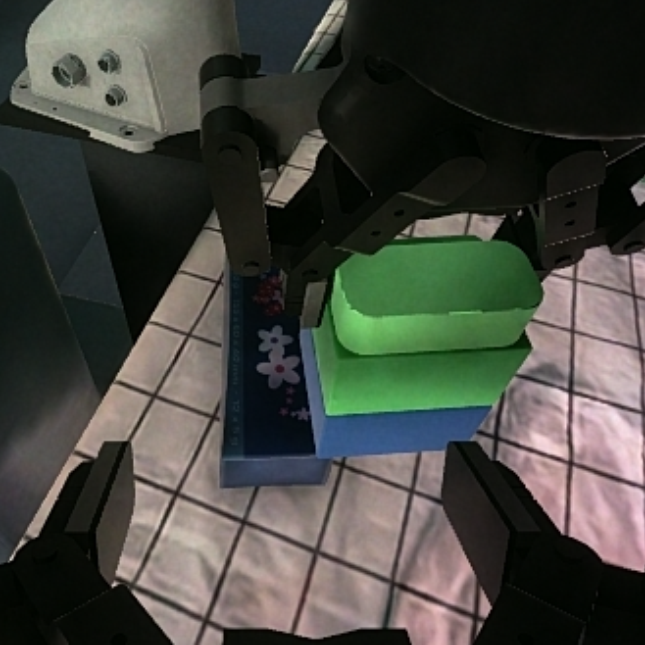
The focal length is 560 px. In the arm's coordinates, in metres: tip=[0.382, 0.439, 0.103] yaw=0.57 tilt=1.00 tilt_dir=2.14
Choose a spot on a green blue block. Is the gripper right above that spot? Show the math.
Green blue block: pixel (330, 446)
Where the gripper would land: (270, 582)
Offset right in the image ≈ 0.022 m
Offset up in the image ≈ 0.031 m
Image right, in the arm's axes = (cos(yaw), sin(yaw)) = (cos(0.57), sin(0.57)) = (0.842, 0.540)
Image up, in the arm's axes = (-sin(yaw), cos(yaw)) = (-0.540, 0.842)
Move = offset right × image right + offset up × image up = 0.022 × (0.842, 0.540) + 0.031 × (-0.540, 0.842) = (0.002, 0.038) m
Goal = tip + move = (0.382, 0.439) + (0.002, 0.038) = (0.384, 0.477) m
Distance to move = √(0.002² + 0.038²) = 0.038 m
Lined up (within 0.02 m)? 0.038 ≥ 0.02, so no
